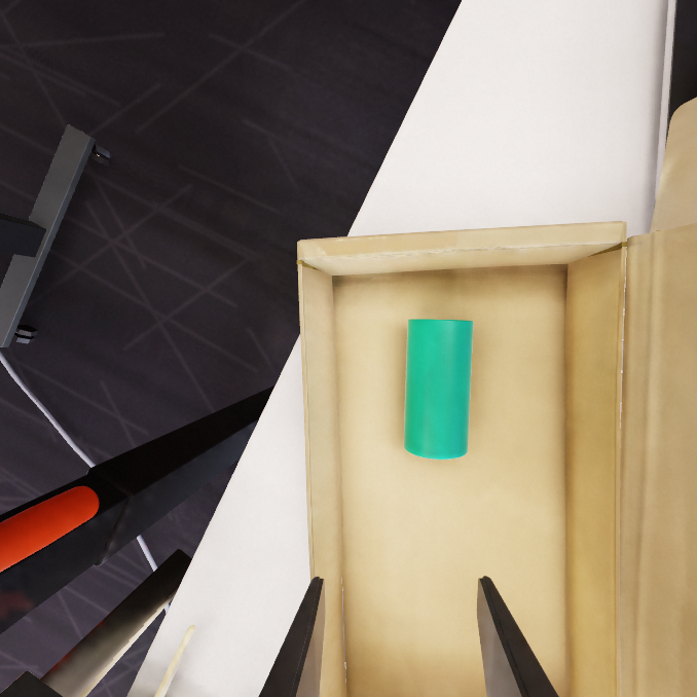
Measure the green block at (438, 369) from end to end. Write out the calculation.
True size ≈ 5.9 cm
Opposite edges: (435, 459), (440, 319)
Apparent size = √((440 - 435)² + (459 - 319)²) = 140 px
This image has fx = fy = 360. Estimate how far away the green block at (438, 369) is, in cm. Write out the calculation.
Depth = focal length · true size / apparent size = 360 · 5.9 / 140 = 15.2 cm
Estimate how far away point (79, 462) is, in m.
1.037
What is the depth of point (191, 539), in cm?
102.1
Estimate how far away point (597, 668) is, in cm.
15.2
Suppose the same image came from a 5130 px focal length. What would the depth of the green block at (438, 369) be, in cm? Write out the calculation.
Depth = focal length · true size / apparent size = 5130 · 5.9 / 140 = 216.2 cm
